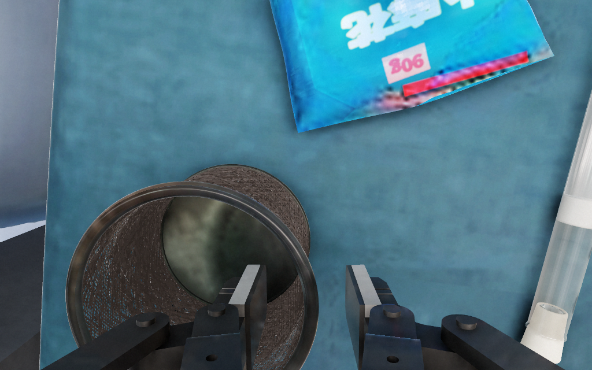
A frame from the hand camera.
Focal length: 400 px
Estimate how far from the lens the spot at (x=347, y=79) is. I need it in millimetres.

187 millimetres

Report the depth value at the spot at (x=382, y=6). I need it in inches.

6.8 inches

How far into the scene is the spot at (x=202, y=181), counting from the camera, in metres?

0.166 metres

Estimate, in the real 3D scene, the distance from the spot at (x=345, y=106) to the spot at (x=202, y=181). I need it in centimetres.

7.7 centimetres

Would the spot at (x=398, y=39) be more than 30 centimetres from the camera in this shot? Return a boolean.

False

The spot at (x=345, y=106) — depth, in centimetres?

19.2 centimetres

